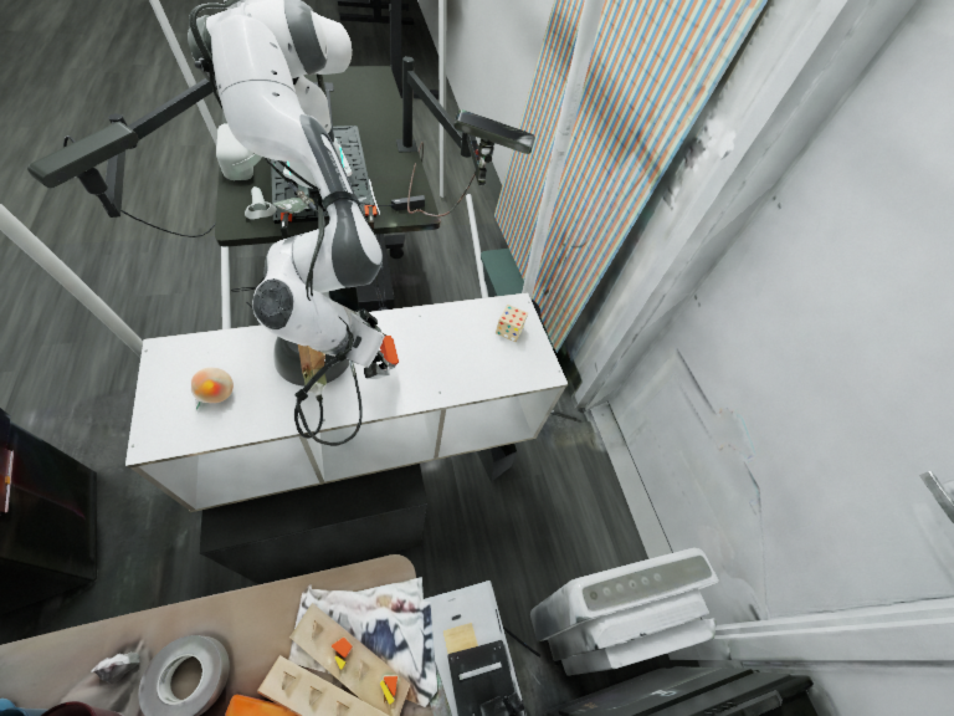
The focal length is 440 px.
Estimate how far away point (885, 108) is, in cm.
84.5
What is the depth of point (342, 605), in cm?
81.0
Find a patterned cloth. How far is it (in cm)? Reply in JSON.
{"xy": [394, 609], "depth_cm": 81.8}
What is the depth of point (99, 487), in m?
1.570
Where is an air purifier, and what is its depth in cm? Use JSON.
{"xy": [578, 614], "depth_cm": 112.1}
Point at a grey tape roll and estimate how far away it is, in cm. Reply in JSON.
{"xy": [216, 674], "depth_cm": 70.0}
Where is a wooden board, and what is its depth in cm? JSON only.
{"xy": [312, 627], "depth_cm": 77.7}
